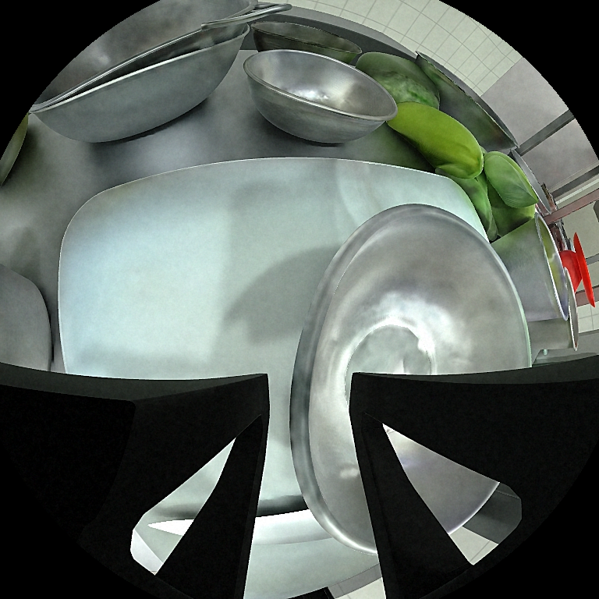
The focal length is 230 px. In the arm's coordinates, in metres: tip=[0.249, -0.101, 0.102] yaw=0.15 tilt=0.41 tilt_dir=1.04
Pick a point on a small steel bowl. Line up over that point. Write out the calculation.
Small steel bowl: pixel (337, 101)
Going straight down, the gripper lands at: (302, 388)
Error right in the image ≈ 0.061 m
Error up in the image ≈ 0.295 m
Image right, in the arm's axes = (cos(yaw), sin(yaw)) = (cos(0.15), sin(0.15)) = (0.989, 0.149)
Image up, in the arm's axes = (-sin(yaw), cos(yaw)) = (-0.149, 0.989)
Move = error right × image right + error up × image up = 0.061 × (0.989, 0.149) + 0.295 × (-0.149, 0.989) = (0.016, 0.301) m
New position = tip + move = (0.249, -0.101) + (0.016, 0.301) = (0.265, 0.200) m
Distance to move = √(0.016² + 0.301²) = 0.301 m
Lined up to begin with (within 0.02 m)? 0.301 ≥ 0.02, so no
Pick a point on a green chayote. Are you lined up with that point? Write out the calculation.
Green chayote: pixel (415, 122)
Going straight down, the gripper lands at: (302, 388)
Error right in the image ≈ 0.162 m
Error up in the image ≈ 0.283 m
Image right, in the arm's axes = (cos(yaw), sin(yaw)) = (cos(0.15), sin(0.15)) = (0.989, 0.149)
Image up, in the arm's axes = (-sin(yaw), cos(yaw)) = (-0.149, 0.989)
Move = error right × image right + error up × image up = 0.162 × (0.989, 0.149) + 0.283 × (-0.149, 0.989) = (0.118, 0.304) m
New position = tip + move = (0.249, -0.101) + (0.118, 0.304) = (0.367, 0.203) m
Distance to move = √(0.118² + 0.304²) = 0.326 m
Lined up (within 0.02 m)? 0.326 ≥ 0.02, so no
